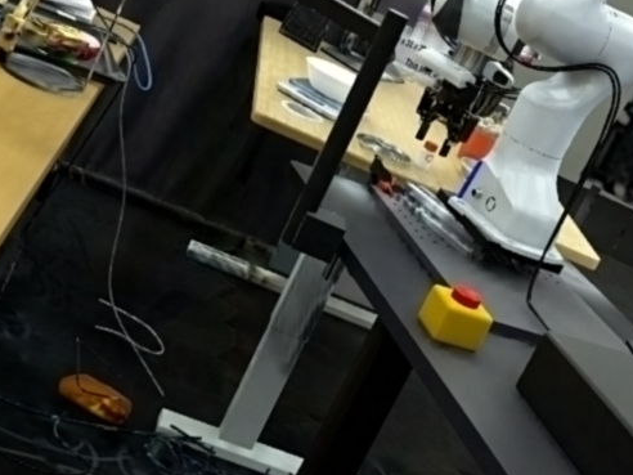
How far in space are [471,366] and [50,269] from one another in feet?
5.530

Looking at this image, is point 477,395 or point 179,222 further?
point 179,222

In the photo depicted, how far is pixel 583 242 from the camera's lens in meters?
2.290

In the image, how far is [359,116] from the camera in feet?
5.141

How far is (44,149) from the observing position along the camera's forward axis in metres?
1.658

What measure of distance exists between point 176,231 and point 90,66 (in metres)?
1.327

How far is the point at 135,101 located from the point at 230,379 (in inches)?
42.82

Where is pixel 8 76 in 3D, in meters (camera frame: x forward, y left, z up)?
(1.894, 0.513, 0.267)

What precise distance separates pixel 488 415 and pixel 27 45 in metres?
1.235

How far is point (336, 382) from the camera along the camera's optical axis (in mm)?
2962

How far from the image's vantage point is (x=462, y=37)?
6.731ft

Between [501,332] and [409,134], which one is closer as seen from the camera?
[501,332]

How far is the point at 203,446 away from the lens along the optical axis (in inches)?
89.05

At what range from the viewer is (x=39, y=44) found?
2061 mm

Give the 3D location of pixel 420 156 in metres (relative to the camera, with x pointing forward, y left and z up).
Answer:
(2.243, -0.210, 0.164)

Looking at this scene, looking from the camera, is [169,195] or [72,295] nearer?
[72,295]

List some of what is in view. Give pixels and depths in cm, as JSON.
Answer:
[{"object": "emergency stop box", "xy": [462, 327], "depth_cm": 142.2}, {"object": "white bowl", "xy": [327, 80], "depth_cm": 230.6}]

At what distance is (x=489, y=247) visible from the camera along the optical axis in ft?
5.615
